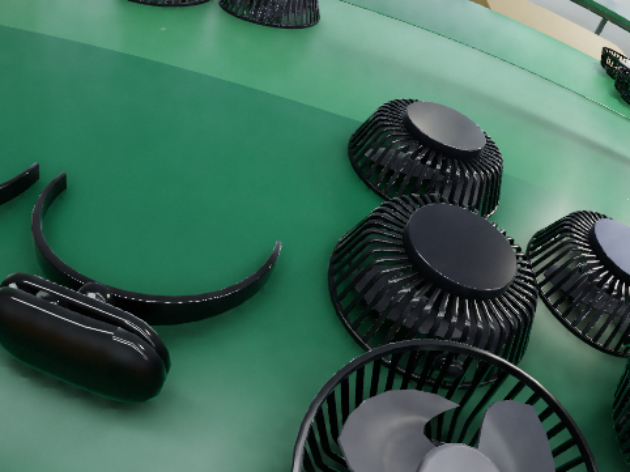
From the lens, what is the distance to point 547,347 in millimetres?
309

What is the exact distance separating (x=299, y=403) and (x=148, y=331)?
87mm

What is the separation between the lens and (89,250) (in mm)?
281

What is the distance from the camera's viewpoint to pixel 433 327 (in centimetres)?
25.3

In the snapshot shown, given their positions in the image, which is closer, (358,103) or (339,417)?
(339,417)

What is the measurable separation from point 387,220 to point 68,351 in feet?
0.64

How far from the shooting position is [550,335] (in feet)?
1.04

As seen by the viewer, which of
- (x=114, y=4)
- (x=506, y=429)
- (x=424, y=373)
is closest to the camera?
(x=506, y=429)

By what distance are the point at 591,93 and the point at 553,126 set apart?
0.29 metres

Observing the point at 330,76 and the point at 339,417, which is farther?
the point at 330,76

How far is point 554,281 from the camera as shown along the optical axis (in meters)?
0.35

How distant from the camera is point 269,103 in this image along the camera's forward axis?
17.66 inches

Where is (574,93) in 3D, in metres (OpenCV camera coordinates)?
(0.447, -0.256, 0.752)

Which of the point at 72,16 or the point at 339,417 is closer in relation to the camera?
the point at 339,417

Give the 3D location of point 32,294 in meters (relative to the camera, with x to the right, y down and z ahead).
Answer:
(-0.128, 0.025, 0.196)

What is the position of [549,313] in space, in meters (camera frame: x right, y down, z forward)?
(0.174, 0.058, 0.334)

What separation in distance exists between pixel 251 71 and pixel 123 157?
0.638 feet

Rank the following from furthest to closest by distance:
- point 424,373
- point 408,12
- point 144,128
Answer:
point 408,12 → point 144,128 → point 424,373

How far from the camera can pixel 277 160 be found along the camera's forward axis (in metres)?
0.39

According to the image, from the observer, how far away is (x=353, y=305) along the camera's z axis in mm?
279

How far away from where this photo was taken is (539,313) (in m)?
0.33

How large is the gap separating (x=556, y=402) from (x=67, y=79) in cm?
46.1

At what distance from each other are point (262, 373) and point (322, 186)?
0.17m
